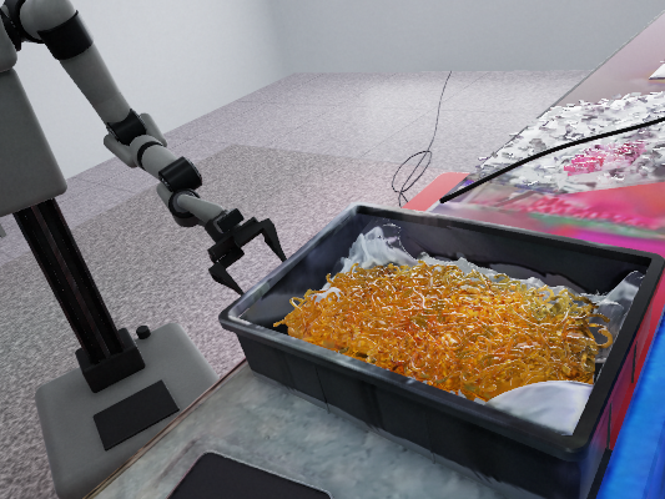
Is the black tray @ 388,404 less than 1000 millimetres from the camera? Reply YES or NO.
YES
Of the surface at 543,357 and the surface at 116,125, which is a longer way from the camera?
the surface at 116,125
Which has the larger depth value, the surface at 543,233 or the tangled orange strands @ 537,376?
the surface at 543,233
What's the depth of the surface at 542,349 in this frame in mm?
569 millimetres
Work out how much farther the surface at 36,230 lies from the camera than the surface at 392,431 does. I need it in mm.
788 millimetres
Guess how far the surface at 290,356 is from the lens. I need it in mm.
624 millimetres
